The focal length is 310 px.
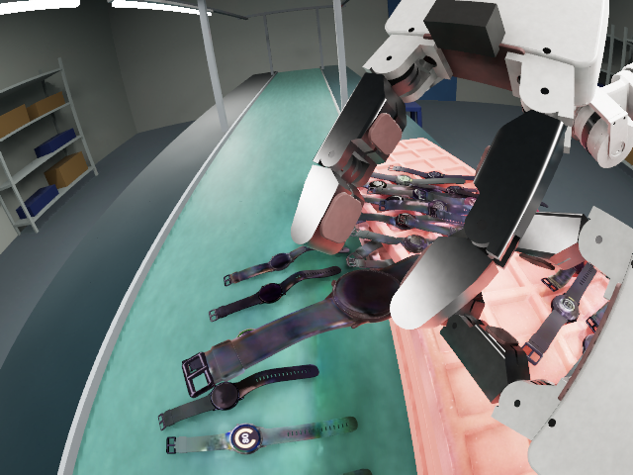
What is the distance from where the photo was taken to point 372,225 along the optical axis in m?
0.561

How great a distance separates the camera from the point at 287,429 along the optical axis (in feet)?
1.078

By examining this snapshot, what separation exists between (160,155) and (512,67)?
133.1 cm

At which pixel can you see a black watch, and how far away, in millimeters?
(224,396), 363 millimeters

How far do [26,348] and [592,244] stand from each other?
0.841 meters

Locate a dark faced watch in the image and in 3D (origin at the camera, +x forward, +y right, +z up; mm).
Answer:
[371,286], at (181, 33, -30)

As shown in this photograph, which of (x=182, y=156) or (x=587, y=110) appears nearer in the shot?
(x=587, y=110)

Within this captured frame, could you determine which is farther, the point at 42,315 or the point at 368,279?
the point at 42,315

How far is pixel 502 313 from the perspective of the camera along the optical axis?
0.301 m

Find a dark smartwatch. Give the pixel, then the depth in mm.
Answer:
[563,313], 273 mm

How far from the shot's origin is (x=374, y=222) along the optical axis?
548mm

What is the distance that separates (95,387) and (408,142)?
97.1 cm

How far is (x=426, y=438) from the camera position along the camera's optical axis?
0.251 m

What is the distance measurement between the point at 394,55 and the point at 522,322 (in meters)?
0.306

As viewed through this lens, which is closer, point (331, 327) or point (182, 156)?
point (331, 327)

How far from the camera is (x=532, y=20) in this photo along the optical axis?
0.116 meters

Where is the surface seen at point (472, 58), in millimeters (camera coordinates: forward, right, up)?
(155, 100, 114)

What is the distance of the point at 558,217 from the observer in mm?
151

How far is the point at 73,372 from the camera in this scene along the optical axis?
372mm

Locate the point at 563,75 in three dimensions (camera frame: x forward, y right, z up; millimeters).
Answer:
(105, 126, 83)
